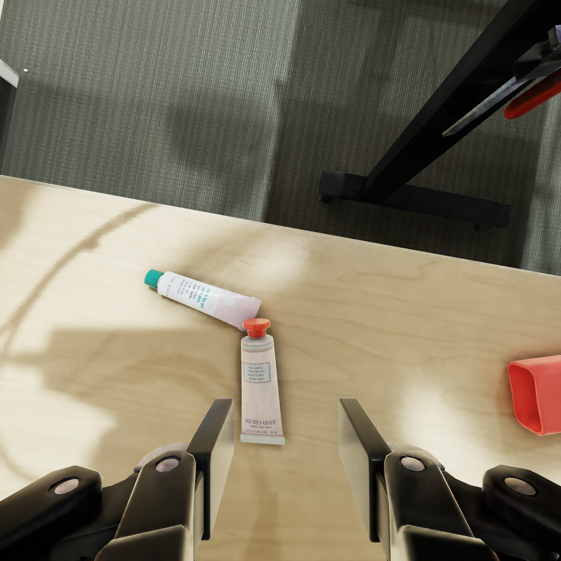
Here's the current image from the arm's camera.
From where this photo was taken, how far away is the small white tube @ [224, 309]? (in centimeters) No need to be exact.
17
From where this photo was taken, how far away is the surface at [212, 551]? (in centimeters) No need to be exact.
17
From where this photo was taken, how far away is the pink tube @ [264, 431]? (in centimeters) No need to be exact.
17
From where this photo was taken, how far away is the surface at [161, 300]? (in centimeters) No need to be exact.
18
From where this photo was taken, how far away is the surface at [97, 444]? (in centimeters) No need to be exact.
18
